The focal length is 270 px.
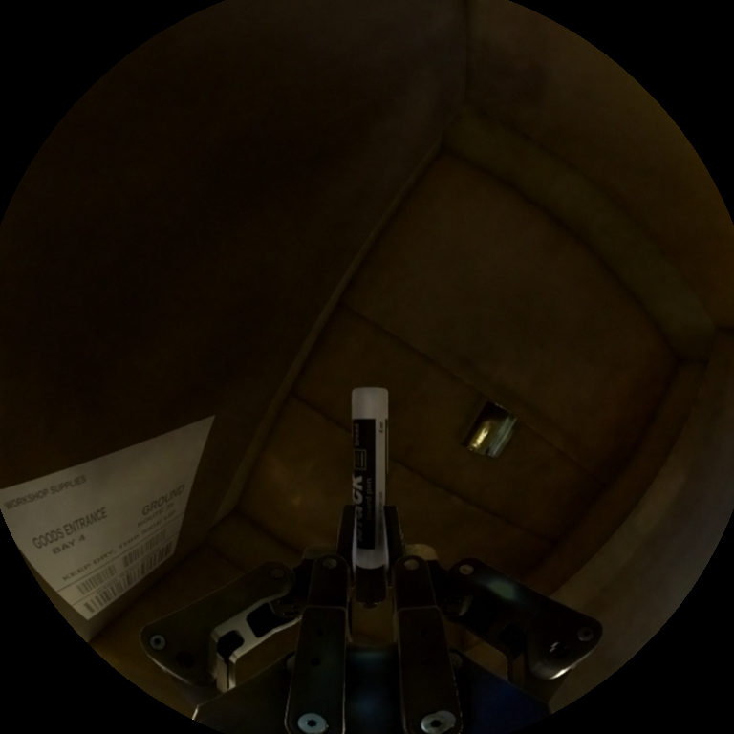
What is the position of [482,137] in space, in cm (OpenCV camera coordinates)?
(9.4, -18.9, 15.1)

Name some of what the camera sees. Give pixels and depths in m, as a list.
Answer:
- metal bracket [494, 429]: 0.204 m

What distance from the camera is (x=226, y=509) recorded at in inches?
9.82

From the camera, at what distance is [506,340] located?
0.208m

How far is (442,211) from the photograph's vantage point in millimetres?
204

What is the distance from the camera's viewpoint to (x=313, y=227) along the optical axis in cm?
9.3

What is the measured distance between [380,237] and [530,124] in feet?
0.511

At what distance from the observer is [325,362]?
0.239 metres

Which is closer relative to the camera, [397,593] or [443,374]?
[397,593]

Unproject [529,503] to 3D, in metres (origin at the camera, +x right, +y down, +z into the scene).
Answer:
(0.169, 0.141, 0.221)

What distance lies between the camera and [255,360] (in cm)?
11.5

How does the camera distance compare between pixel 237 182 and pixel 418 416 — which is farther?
pixel 418 416

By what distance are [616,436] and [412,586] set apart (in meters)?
0.284

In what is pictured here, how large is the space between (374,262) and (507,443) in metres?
0.202

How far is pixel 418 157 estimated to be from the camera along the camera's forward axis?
125mm

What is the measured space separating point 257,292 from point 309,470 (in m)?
0.207

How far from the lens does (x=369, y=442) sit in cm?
11.9
